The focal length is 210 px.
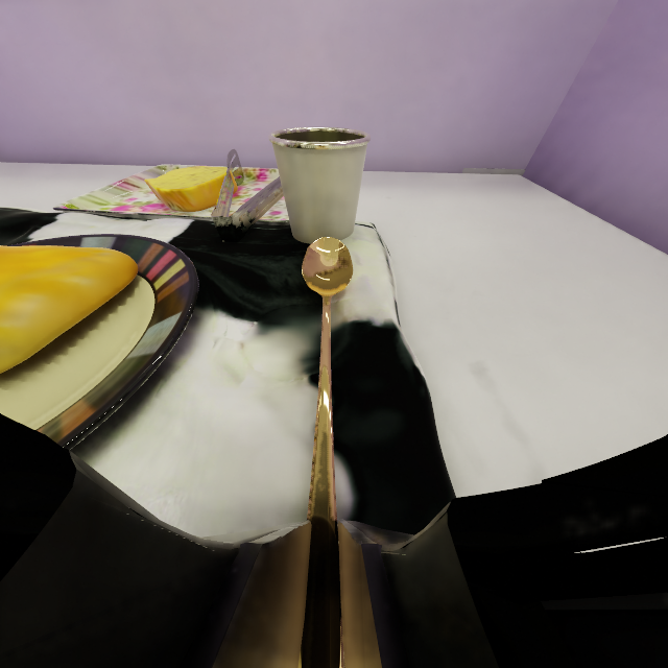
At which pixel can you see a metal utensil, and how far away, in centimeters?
(326, 625), 5.6 centimeters

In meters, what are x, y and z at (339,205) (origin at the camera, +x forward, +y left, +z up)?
(0.176, -0.005, 0.107)

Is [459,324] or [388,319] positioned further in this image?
[459,324]

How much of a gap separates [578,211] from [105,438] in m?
0.553

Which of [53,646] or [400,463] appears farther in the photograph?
[400,463]

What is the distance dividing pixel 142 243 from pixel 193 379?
0.481 ft

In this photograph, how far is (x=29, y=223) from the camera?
228 mm

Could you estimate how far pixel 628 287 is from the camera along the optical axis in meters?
0.192

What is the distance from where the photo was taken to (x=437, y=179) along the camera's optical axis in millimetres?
407

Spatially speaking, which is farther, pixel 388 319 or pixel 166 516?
pixel 388 319

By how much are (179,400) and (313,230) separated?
0.163 metres

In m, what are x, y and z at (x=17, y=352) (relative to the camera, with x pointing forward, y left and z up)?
(0.106, 0.158, -0.009)

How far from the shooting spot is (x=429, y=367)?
136 mm

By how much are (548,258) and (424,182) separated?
270 mm

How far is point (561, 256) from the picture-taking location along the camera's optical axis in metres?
0.227

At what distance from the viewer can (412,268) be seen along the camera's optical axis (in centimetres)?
20.9

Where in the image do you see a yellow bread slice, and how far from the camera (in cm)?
(185,196), 26.6 cm

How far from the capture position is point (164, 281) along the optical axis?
155 mm

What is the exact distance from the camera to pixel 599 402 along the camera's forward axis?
0.122 metres

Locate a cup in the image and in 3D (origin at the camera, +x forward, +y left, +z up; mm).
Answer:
[329, 205], at (173, 4, 106)
